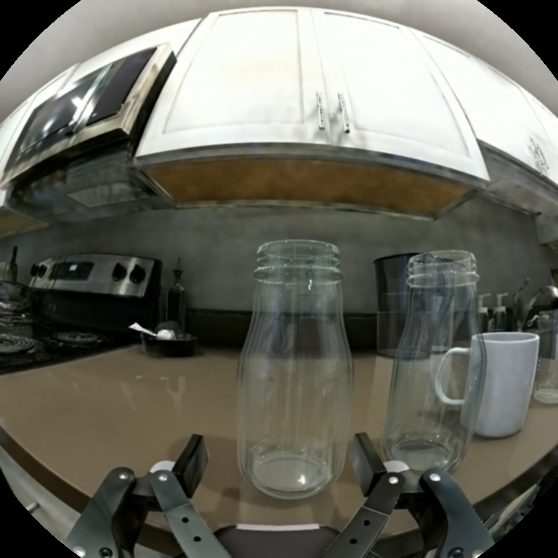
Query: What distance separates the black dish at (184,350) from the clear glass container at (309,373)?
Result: Around 45.6 cm.
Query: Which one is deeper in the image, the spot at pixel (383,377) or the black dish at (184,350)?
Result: The black dish at (184,350).
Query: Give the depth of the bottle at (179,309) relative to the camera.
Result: Around 65.0 cm.
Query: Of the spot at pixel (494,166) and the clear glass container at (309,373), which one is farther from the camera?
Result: The spot at pixel (494,166).
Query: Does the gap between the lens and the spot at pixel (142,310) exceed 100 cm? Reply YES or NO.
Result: NO.
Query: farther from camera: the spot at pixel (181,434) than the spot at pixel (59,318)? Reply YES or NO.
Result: NO.
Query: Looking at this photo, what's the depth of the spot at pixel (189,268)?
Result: Around 72.7 cm.
